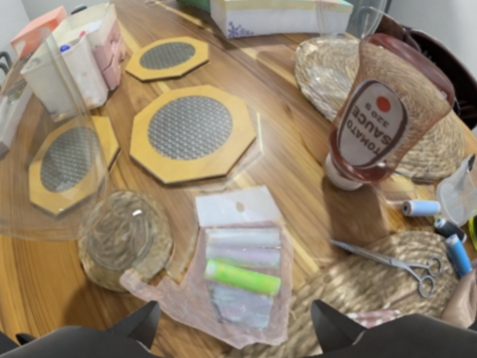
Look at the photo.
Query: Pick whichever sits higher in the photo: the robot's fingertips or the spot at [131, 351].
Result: The robot's fingertips are higher in the photo.
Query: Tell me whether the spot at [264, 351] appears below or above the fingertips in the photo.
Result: The spot at [264, 351] appears below the fingertips in the photo.
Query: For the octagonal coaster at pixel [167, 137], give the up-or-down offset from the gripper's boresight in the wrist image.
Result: Jog 99 mm up.
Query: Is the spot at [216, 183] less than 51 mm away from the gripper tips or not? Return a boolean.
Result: False
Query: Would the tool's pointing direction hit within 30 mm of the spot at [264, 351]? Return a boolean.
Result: False
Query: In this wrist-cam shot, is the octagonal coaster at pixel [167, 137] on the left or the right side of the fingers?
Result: I'd say left.
